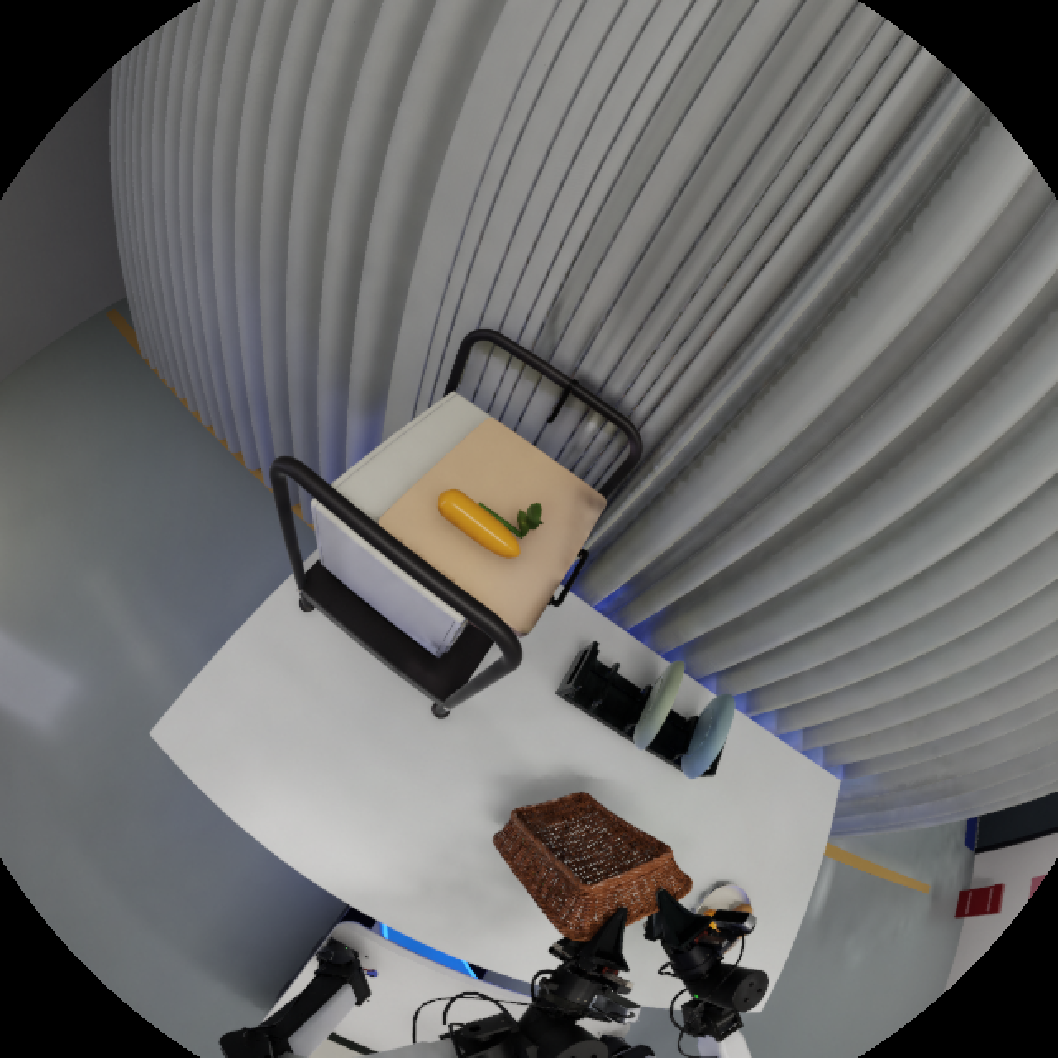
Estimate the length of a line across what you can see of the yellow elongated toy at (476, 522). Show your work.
True size ~ 12.2 cm
Edge pixels: (439, 494), (518, 554)
Size in pixels = sqrt((518 - 439)**2 + (554 - 494)**2) = 99 px
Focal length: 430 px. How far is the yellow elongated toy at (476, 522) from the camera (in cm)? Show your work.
Distance from the camera = focal length * true size / size in pixels = 430 * 12.2 / 99 = 53.0 cm
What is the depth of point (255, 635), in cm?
66.2
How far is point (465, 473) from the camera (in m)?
0.59
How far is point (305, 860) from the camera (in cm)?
49.3
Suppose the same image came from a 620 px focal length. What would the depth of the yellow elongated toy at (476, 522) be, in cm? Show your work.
Distance from the camera = focal length * true size / size in pixels = 620 * 12.2 / 99 = 76.4 cm
